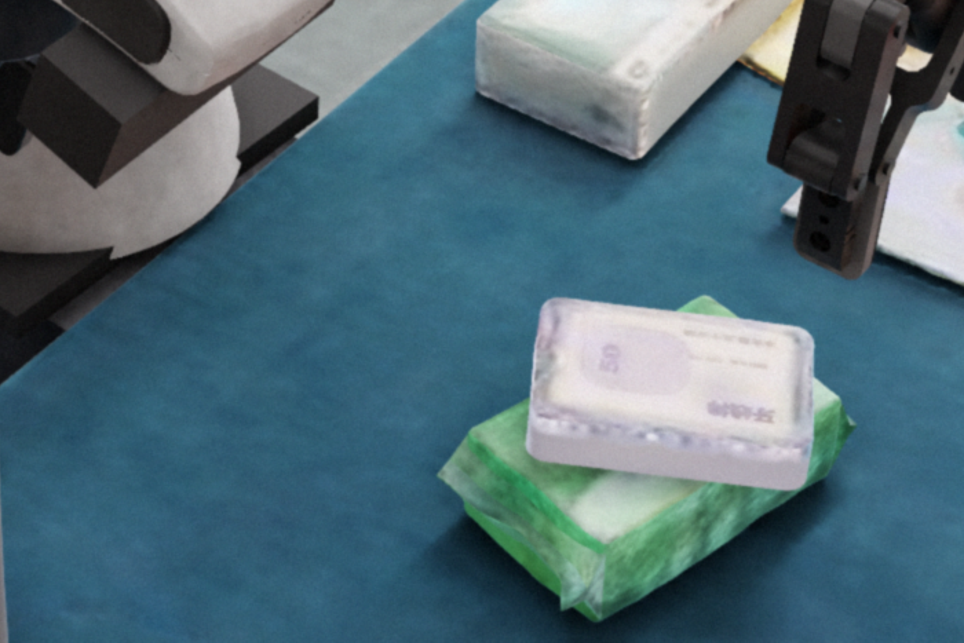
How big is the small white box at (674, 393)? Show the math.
True size ≈ 9.2 cm
Endpoints: (531, 377), (813, 410)
Size in the image = sqrt((813 - 531)^2 + (410 - 377)^2) = 284 px
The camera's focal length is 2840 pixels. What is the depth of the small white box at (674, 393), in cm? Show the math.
Distance from the camera = focal length * true size / size in the image = 2840 * 9.2 / 284 = 92.0 cm
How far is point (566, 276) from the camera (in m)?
1.062
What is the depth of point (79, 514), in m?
0.964
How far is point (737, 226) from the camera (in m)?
1.085
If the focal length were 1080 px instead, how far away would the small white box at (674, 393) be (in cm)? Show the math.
Distance from the camera = focal length * true size / size in the image = 1080 * 9.2 / 284 = 35.0 cm
